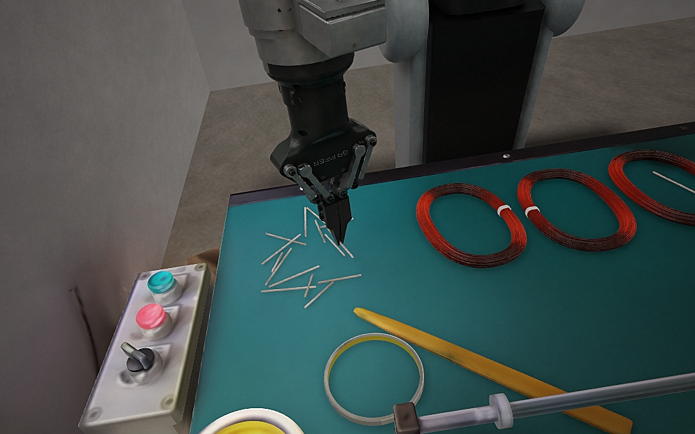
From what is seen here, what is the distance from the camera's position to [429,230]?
19.67 inches

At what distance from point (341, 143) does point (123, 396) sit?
27.4 centimetres

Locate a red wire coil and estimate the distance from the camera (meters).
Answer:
(431, 232), 0.496 meters

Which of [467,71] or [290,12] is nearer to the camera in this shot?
[290,12]

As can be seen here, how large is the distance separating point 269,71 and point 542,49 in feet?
1.582

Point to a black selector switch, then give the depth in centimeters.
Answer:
(139, 360), 36.2 centimeters

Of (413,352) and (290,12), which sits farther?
(413,352)

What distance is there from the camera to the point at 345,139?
0.388 meters

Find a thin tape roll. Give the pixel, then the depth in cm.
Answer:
(345,413), 34.4 cm

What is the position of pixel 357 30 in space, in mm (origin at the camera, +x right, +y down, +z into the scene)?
(6, -108, 262)

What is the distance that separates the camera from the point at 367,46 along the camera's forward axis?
0.888 feet

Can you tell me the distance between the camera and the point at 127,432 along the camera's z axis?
364 mm

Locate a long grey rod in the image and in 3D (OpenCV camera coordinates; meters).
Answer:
(493, 414), at (0.092, 0.125, 0.285)

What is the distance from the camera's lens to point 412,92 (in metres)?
0.670

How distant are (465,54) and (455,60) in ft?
0.053

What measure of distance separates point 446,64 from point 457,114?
9.2cm

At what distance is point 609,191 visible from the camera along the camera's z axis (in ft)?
1.684

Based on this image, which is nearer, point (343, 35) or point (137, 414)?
point (343, 35)

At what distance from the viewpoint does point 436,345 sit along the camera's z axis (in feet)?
1.265

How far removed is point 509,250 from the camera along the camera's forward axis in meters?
0.456

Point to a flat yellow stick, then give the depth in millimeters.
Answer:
(435, 345), 386 millimeters

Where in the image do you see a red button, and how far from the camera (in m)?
[146, 313], 0.407 m

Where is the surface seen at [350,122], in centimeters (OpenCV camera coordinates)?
(0.3, -8.0, 38.4)
